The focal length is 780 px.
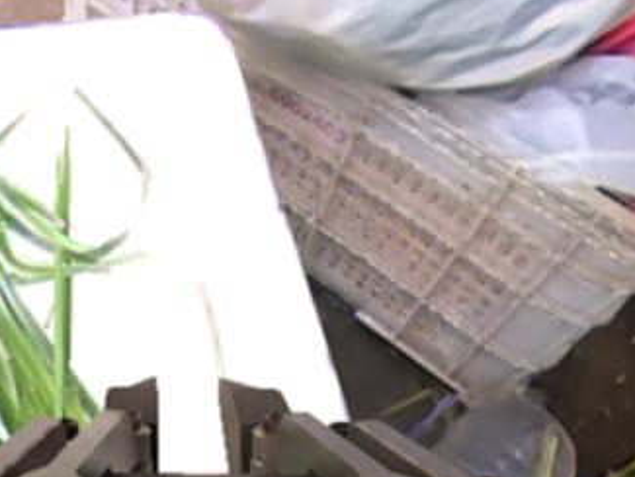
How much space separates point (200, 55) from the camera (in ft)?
1.425

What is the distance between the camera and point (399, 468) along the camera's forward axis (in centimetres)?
13.9

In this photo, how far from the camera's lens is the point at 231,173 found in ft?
1.293

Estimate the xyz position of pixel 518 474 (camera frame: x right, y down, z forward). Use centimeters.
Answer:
(15.7, 19.7, 72.2)

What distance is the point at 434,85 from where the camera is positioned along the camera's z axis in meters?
0.572

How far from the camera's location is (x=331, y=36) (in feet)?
1.759

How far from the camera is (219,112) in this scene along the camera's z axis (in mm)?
414

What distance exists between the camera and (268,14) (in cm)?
52.5

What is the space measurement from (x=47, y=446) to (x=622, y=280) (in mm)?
554

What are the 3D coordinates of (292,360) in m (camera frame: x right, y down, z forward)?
(-0.014, 0.053, 0.346)

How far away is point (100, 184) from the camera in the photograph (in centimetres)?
39.9
